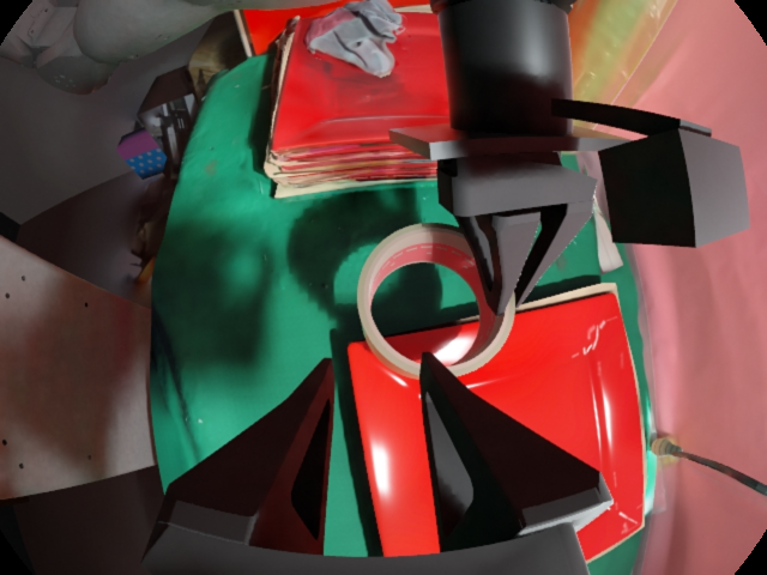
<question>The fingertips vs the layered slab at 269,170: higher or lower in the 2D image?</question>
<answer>lower</answer>
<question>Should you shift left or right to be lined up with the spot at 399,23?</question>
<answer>right</answer>
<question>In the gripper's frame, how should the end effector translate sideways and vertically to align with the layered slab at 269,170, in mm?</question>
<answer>left by 95; up by 48</answer>
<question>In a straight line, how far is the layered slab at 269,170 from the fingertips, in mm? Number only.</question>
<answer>223</answer>
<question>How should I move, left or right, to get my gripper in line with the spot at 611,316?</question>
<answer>right</answer>
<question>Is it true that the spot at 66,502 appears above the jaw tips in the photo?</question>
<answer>no</answer>
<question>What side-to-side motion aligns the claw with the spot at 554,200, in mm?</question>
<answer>right by 72</answer>
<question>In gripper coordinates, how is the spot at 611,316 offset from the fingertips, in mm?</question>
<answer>right by 220; down by 59; forward by 104</answer>
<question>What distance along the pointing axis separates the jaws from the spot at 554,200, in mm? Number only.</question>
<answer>26</answer>
